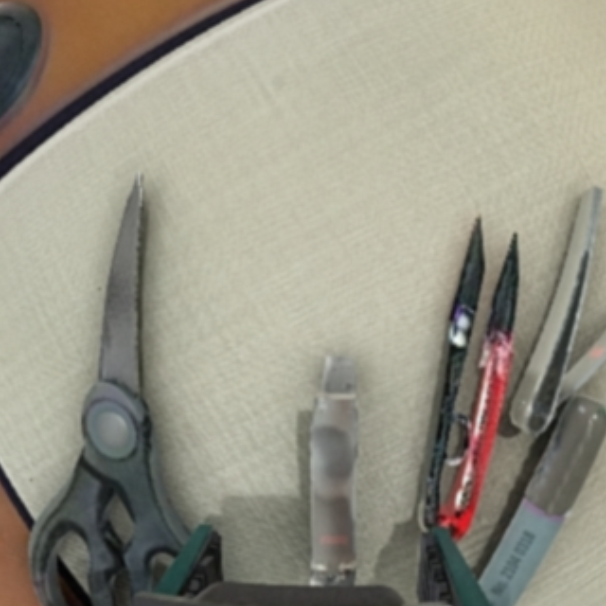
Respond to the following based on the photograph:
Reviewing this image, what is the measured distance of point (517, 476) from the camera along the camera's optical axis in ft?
0.465

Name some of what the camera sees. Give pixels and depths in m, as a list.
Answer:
- dark grey scissors [124,472]: 0.140 m
- grey marker [497,576]: 0.128 m

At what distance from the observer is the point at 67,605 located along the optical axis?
15.4 cm

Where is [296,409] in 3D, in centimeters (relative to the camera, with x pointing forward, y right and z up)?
(14.6, -0.2, -3.3)

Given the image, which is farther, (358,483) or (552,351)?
(358,483)

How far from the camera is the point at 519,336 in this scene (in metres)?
0.140

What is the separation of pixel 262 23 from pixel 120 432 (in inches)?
5.57

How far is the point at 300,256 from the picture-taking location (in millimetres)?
144

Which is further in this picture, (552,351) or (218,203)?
(218,203)

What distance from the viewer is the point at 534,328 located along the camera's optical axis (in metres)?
0.140

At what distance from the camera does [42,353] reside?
0.500ft

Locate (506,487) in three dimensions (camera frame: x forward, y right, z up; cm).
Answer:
(14.2, 6.8, -6.2)

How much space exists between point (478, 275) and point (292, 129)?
0.073 meters

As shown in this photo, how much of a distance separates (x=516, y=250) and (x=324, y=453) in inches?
3.33

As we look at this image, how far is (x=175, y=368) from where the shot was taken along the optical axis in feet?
0.488

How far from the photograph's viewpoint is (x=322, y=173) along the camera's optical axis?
0.469ft

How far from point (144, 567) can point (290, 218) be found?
128 millimetres
